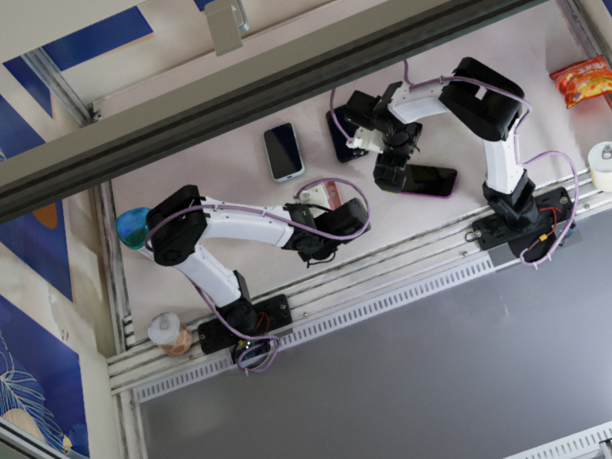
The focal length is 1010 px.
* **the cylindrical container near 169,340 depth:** 7 ft
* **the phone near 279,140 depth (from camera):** 8 ft
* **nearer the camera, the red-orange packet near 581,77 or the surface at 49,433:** the surface at 49,433
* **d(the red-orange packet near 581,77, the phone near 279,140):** 2 ft
